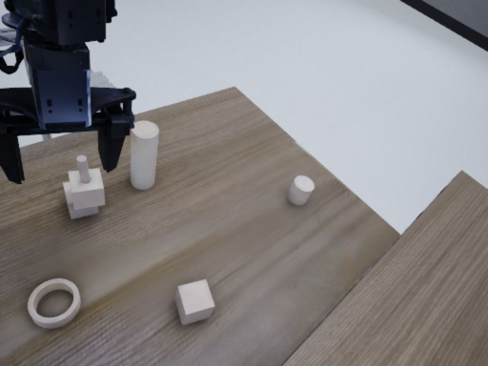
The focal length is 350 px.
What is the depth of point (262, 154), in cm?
54.2
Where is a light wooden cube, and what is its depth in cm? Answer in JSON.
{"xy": [187, 300], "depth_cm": 33.4}
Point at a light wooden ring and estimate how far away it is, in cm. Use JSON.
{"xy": [73, 288], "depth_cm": 33.0}
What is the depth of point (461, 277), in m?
0.299
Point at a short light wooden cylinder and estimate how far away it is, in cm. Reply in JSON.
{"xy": [296, 193], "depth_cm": 47.7}
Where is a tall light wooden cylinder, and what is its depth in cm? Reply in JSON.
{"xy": [142, 139], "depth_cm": 37.8}
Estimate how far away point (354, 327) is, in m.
0.245
